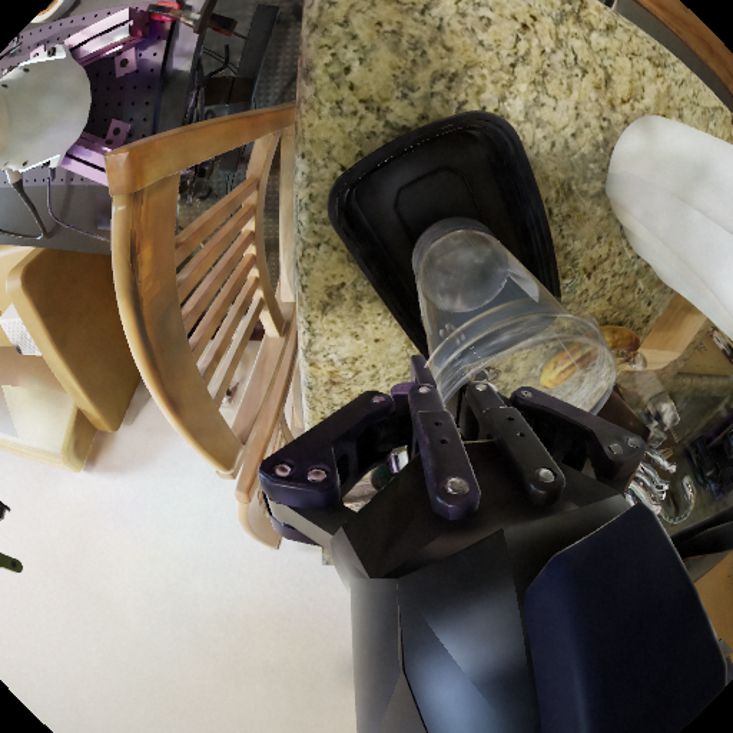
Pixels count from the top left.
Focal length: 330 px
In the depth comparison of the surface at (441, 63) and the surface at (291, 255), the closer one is the surface at (441, 63).
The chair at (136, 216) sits 175 mm from the camera.
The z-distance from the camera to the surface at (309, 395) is 429 mm.
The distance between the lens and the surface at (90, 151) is 278 mm.
